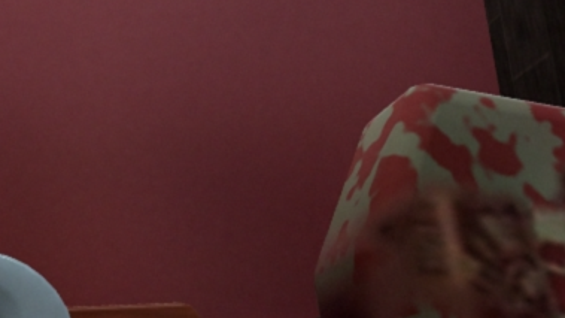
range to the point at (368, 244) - 75.1 centimetres
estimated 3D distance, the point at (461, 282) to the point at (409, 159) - 11.4 centimetres
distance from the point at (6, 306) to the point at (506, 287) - 54.1 centimetres
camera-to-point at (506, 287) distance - 77.8 centimetres
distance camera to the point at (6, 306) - 32.4 centimetres
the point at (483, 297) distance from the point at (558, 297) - 7.7 centimetres
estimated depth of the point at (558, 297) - 79.6 centimetres
